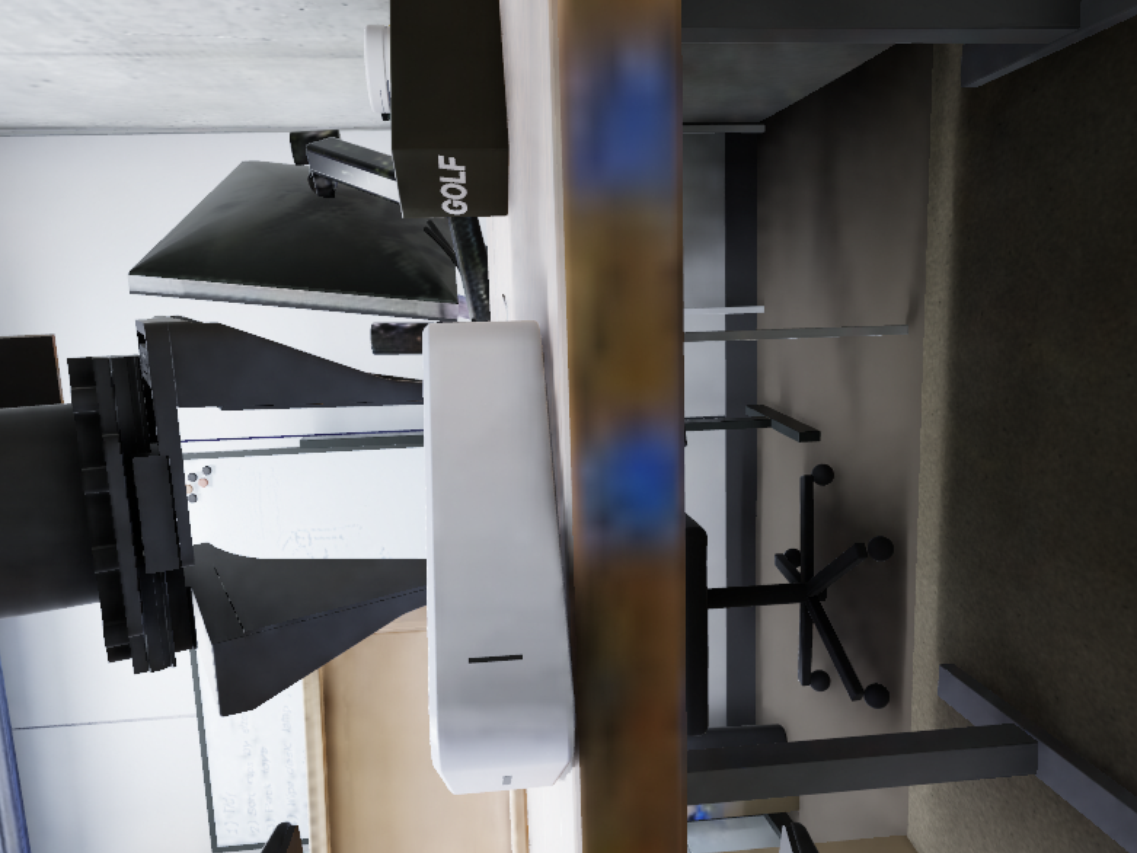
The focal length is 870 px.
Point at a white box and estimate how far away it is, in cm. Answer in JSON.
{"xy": [526, 670], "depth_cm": 16.4}
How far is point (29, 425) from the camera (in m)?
0.226
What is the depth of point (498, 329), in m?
0.198
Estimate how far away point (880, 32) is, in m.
1.199
